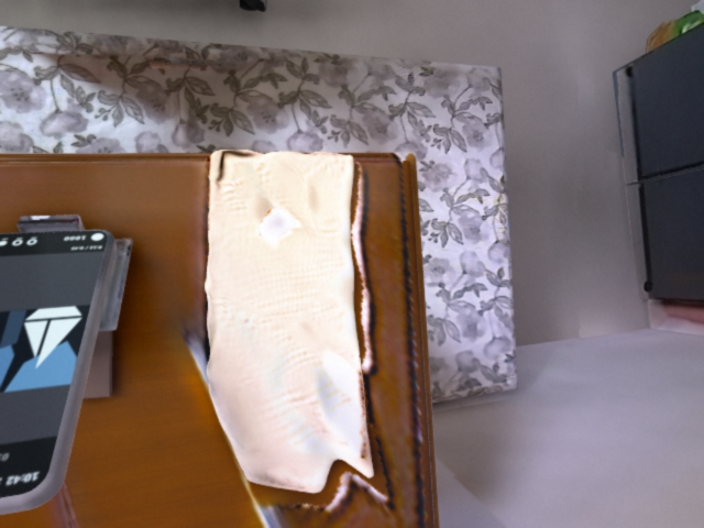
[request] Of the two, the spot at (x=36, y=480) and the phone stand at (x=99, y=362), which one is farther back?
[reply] The phone stand at (x=99, y=362).
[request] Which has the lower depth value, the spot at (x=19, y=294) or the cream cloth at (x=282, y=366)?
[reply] The spot at (x=19, y=294).
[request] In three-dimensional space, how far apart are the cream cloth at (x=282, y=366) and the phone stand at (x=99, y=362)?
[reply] 12.2 cm.
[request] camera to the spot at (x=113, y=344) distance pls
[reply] 29.2 cm.
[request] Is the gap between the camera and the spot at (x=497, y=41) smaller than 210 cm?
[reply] Yep.
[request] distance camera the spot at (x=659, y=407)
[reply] 83.4 cm.
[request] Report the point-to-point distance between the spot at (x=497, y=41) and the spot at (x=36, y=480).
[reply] 169.8 cm.
